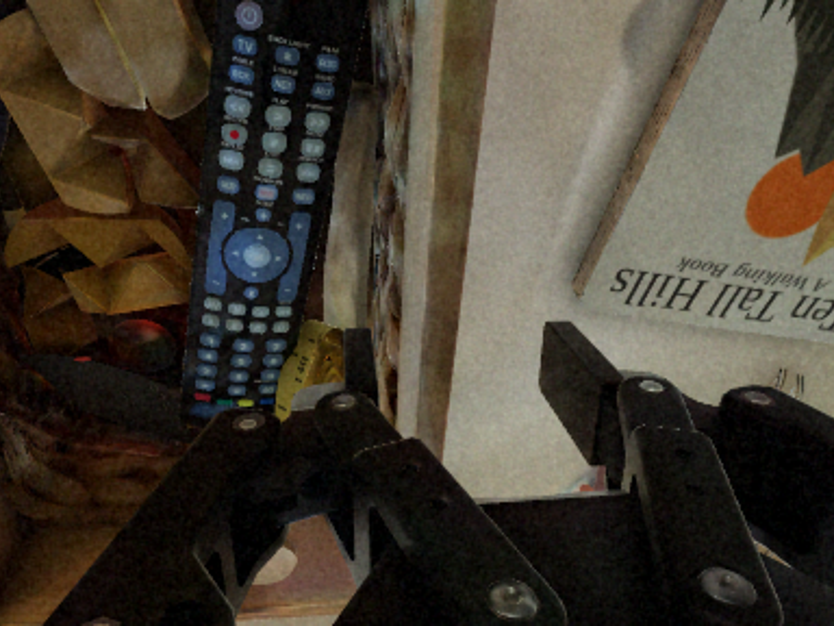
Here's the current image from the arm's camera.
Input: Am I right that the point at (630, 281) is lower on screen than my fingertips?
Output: no
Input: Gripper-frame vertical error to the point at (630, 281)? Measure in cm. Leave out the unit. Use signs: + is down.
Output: 2
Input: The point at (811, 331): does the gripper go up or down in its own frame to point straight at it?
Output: down
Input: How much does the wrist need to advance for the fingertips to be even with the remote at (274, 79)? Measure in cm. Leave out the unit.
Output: 7
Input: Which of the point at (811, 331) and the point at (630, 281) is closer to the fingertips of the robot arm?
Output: point at (630, 281)
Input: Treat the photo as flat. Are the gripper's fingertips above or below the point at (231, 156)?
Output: below
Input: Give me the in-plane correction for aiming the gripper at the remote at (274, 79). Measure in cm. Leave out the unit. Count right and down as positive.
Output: [-5, -7]
